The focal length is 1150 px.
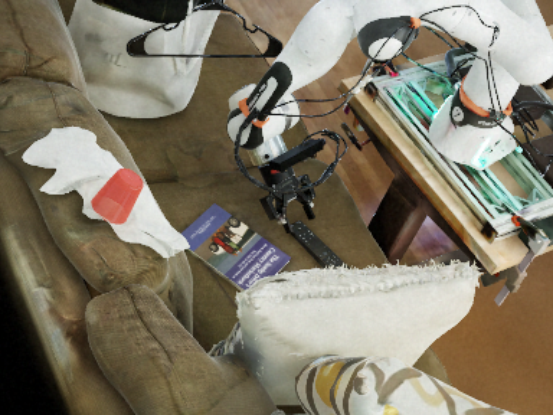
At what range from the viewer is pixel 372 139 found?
2.800 meters

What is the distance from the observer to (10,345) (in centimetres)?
217.5

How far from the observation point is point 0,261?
214.9 cm

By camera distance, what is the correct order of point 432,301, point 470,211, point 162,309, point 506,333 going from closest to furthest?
point 162,309
point 432,301
point 470,211
point 506,333

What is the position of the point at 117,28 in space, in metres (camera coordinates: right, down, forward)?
(-0.362, -0.408, 2.621)

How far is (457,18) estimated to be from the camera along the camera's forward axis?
232.5 centimetres

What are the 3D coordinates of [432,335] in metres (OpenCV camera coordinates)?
(0.307, 0.250, 2.279)

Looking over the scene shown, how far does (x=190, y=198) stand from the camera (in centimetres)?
275.8

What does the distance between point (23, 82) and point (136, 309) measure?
0.581 metres

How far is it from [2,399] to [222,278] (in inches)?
23.17

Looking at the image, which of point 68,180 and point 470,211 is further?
point 470,211

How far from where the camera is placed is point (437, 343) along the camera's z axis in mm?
3314

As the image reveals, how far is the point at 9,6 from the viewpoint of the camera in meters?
2.419

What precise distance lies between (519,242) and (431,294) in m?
0.460

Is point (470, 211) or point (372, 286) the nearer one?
point (372, 286)

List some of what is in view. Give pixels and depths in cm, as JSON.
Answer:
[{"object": "red cup", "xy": [111, 209], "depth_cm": 208.9}, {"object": "white cloth", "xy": [68, 159], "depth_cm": 212.9}, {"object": "purple book", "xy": [239, 251], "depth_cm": 268.0}, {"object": "cream fringed pillow", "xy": [380, 311], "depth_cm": 219.2}]

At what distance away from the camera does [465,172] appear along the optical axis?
2.695 meters

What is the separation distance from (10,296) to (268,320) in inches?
18.85
